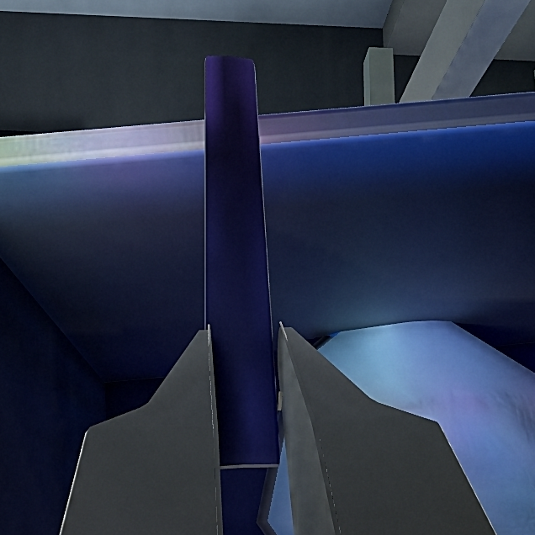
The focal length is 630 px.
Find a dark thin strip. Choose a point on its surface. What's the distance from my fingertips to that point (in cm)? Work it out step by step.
Where the fingertips would meet: pixel (239, 338), depth ≈ 9.7 cm
Dark thin strip: pixel (248, 414), depth ≈ 8.9 cm
Forward = object depth - fingertip depth = 8.9 - 9.7 = -0.8 cm
Right of the fingertips ≈ 0.1 cm
Down from the fingertips ≈ 1.0 cm
Total distance = √(forward² + right² + down²) = √((-0.8)² + 0.1² + 1.0²) = 1.3 cm
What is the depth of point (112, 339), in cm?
40.8
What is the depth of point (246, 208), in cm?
10.8
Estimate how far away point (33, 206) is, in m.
0.23
